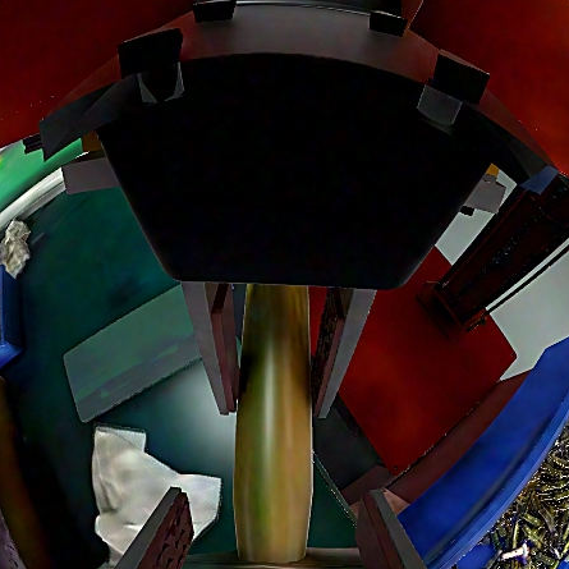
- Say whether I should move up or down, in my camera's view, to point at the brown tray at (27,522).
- Down.
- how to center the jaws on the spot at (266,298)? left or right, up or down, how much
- 0.4 cm to the left and 6.9 cm up.
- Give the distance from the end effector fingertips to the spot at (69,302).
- 32.6 cm.
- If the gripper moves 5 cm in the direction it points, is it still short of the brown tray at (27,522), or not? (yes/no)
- Yes.
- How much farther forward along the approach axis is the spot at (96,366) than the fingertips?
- 16.7 cm.
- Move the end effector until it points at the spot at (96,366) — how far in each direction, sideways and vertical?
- 18.0 cm to the left and 0.6 cm up.
